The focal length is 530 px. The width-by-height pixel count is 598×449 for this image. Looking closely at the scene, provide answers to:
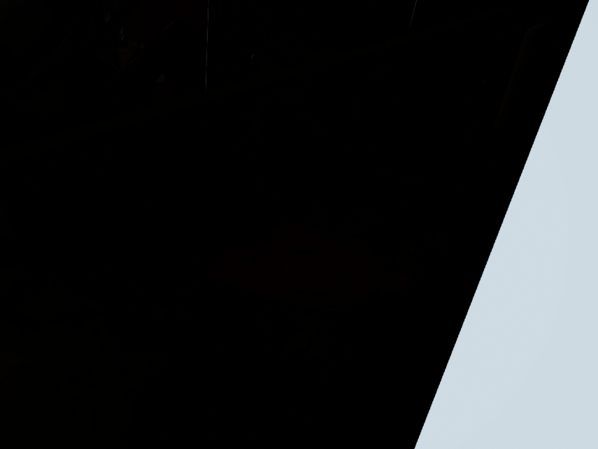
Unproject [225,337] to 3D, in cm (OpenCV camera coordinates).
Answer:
(-6.5, 10.1, 47.3)

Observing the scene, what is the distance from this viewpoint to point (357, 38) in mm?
1106

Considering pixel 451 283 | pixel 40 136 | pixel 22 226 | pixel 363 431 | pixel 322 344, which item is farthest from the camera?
pixel 451 283

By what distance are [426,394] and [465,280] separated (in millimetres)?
371

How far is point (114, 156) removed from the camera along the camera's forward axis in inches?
10.88

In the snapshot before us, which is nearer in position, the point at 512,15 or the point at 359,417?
the point at 359,417

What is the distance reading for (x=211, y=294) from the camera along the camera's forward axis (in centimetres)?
52.1

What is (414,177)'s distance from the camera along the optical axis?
81.3cm

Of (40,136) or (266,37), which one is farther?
(266,37)

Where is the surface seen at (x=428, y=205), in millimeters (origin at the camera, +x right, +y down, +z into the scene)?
(182, -27, 742)

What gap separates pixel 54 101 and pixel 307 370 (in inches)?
11.09

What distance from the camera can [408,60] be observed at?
81.8cm

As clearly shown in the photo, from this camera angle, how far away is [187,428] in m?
0.389

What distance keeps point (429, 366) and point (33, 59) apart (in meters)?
0.856

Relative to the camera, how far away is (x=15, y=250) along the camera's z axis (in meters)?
0.244

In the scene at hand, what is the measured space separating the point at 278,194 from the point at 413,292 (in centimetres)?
24.3

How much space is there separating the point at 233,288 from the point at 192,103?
38.6 centimetres

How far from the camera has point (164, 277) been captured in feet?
1.754

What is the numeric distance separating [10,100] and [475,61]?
0.828m

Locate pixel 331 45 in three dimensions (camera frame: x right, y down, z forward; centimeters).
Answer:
(7.1, -38.4, 114.3)

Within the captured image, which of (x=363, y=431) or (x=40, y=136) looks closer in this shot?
(x=40, y=136)

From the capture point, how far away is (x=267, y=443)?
387 mm

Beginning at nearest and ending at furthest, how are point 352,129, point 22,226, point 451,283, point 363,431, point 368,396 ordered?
1. point 22,226
2. point 368,396
3. point 363,431
4. point 451,283
5. point 352,129
